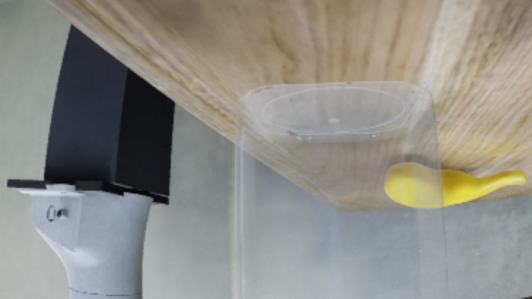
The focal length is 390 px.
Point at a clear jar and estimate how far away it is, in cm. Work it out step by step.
Position in the image: (330, 148)
Edge pixels: (234, 236), (445, 230)
Size in pixels = sqrt((445 - 234)**2 + (236 - 230)**2) = 211 px
Real size ~ 7.9 cm
Distance from the camera = focal length * real size / size in pixels = 390 * 7.9 / 211 = 14.6 cm
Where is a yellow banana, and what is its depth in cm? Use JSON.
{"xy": [457, 181], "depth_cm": 36.3}
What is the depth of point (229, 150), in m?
1.020
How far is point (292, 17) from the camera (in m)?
0.108
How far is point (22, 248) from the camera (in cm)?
99.0
